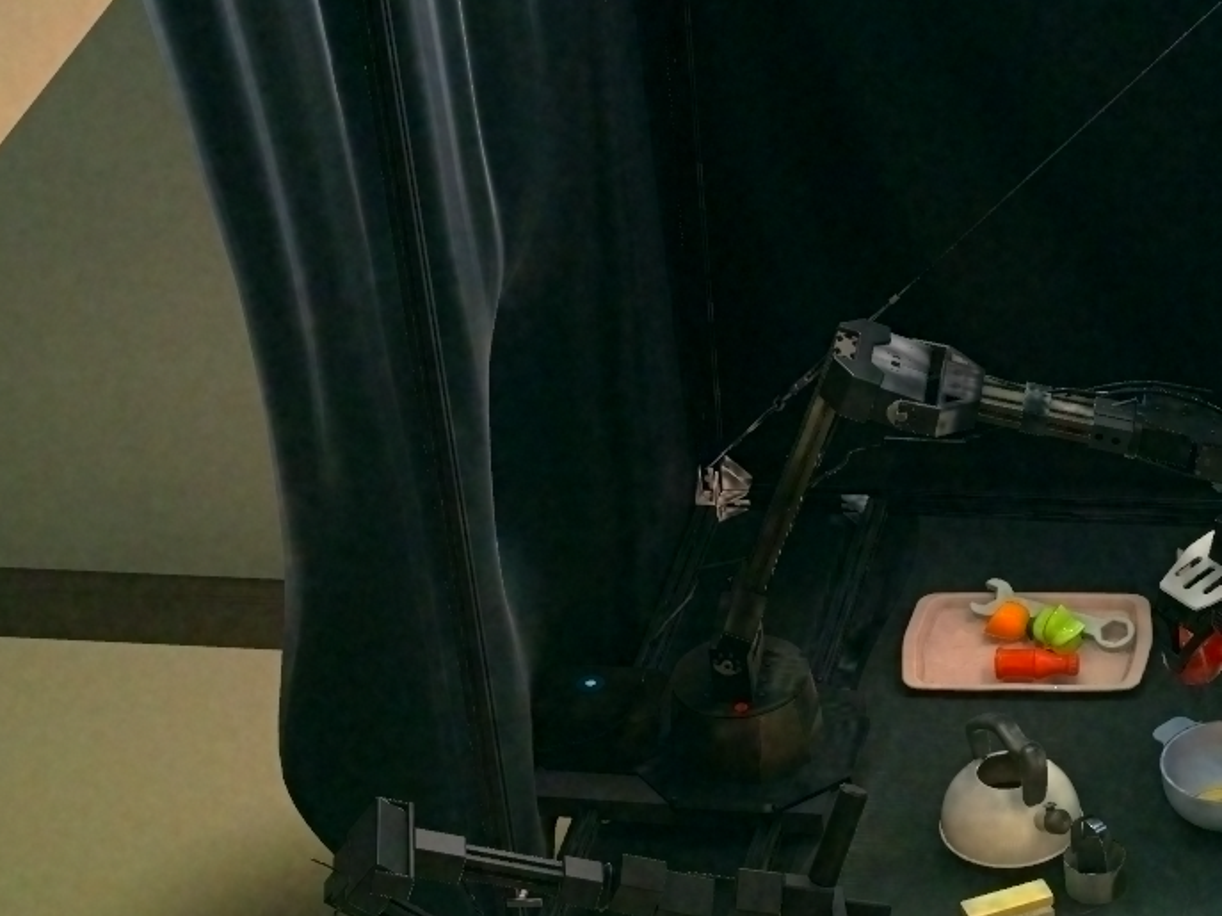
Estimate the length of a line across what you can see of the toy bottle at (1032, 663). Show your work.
Physical size ≈ 7.7 cm
Edge pixels: (994, 663), (1079, 663)
Apparent size = 1079 − 994 = 85 px
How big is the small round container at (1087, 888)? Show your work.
Physical size ≈ 7.8 cm
Edge pixels: (1091, 814), (1097, 903)
Apparent size = √((1097 − 1091)² + (903 − 814)²) = 89 px
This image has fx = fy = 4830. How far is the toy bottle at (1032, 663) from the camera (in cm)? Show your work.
Distance = focal length × physical size ÷ apparent size = 4830 × 7.7 ÷ 85 = 437.5 cm
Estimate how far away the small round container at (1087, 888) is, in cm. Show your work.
Distance = focal length × physical size ÷ apparent size = 4830 × 7.8 ÷ 89 = 423.3 cm
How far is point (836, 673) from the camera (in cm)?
445.1
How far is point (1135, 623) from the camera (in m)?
4.442
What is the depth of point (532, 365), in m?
4.304
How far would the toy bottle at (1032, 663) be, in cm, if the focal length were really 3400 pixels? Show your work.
Distance = focal length × physical size ÷ apparent size = 3400 × 7.7 ÷ 85 = 308.0 cm
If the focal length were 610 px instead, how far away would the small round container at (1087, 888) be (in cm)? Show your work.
Distance = focal length × physical size ÷ apparent size = 610 × 7.8 ÷ 89 = 53.5 cm
